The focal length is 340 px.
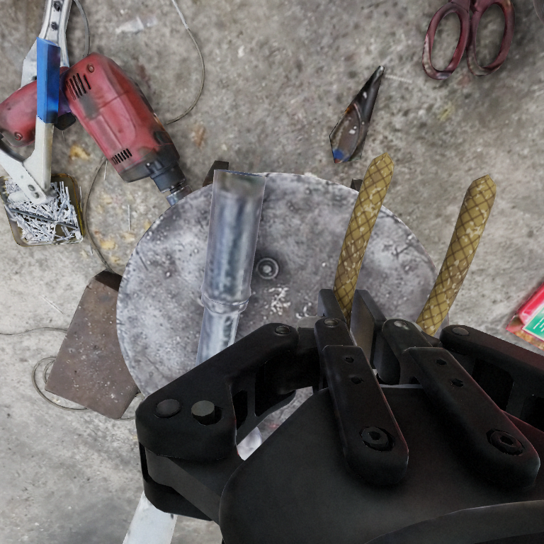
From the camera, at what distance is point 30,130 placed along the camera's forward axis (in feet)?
1.374

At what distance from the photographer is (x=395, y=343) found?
11.0 centimetres

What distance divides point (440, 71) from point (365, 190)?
363 millimetres

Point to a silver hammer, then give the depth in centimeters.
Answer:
(227, 209), 18.4 centimeters

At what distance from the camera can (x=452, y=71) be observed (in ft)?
1.296

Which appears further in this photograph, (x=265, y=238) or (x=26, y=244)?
(x=26, y=244)

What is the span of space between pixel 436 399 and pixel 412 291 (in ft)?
0.513

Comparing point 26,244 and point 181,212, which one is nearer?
point 181,212

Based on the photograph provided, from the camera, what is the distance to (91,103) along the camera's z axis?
0.383m

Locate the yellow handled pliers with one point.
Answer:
(450, 273)

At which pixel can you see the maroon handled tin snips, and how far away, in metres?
(477,10), 0.372 metres

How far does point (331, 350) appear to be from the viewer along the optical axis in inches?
3.77

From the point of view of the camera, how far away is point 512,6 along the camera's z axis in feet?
1.211

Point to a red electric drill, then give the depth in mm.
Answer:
(113,95), 379 mm

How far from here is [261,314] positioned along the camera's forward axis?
237 millimetres

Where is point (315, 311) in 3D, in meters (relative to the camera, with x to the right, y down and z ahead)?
(0.030, 0.027, 0.234)

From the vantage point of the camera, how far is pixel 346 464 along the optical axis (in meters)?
0.067

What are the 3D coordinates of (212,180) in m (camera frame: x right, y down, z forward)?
(-0.065, -0.099, 0.369)

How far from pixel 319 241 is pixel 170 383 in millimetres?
149

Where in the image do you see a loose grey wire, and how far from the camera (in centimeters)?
(185, 27), 40.2 centimeters

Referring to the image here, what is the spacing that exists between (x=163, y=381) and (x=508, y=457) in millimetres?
241

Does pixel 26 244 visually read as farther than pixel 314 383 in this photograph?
Yes
